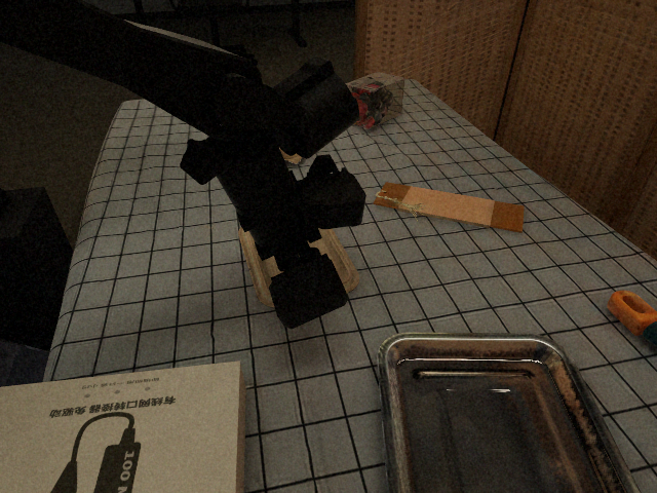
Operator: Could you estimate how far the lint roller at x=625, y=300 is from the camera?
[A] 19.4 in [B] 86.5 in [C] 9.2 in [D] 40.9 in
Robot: [A] 19.4 in
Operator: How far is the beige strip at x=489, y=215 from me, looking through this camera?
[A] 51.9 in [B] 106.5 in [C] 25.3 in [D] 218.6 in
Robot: [C] 25.3 in
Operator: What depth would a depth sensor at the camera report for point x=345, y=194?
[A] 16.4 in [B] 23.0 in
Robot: [A] 16.4 in
